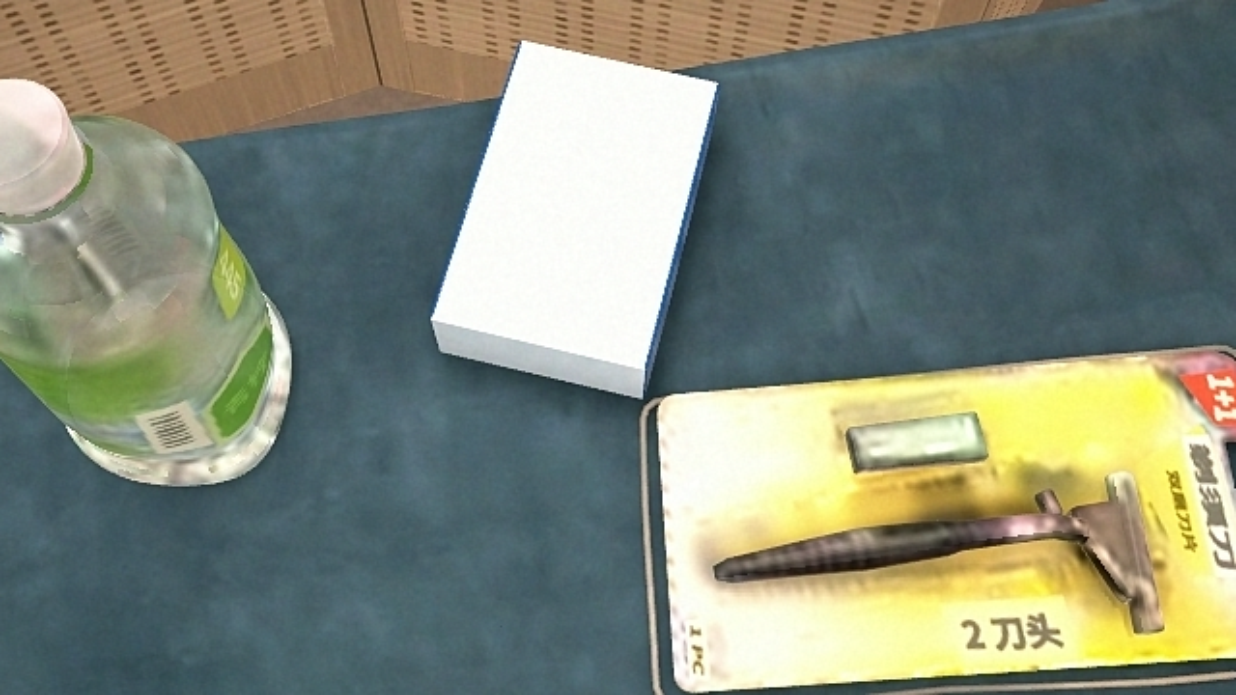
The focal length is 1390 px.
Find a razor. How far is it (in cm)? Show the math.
Location: (1068, 506)
Opposite edges: (934, 371), (954, 675)
Apparent span = √((954 - 934)² + (675 - 371)²) = 305 px
Real span ≈ 9.2 cm
Depth = focal length × real span / apparent span = 1390 × 9.2 / 305 = 41.9 cm
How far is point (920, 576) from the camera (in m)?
0.40
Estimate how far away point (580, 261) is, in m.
0.42
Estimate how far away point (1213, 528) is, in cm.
41.1
